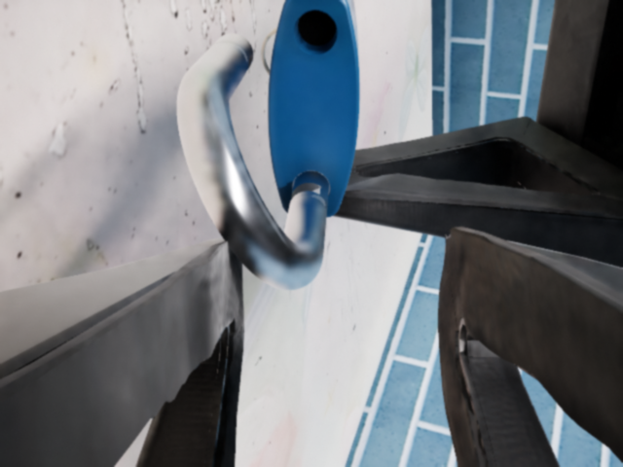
camera-nearest of the surface at <261, 138> and the blue padlock at <305, 83>: the blue padlock at <305, 83>
the surface at <447, 67> / the blue padlock at <305, 83> distance: 616mm
measured depth of the surface at <139, 201>: 208mm
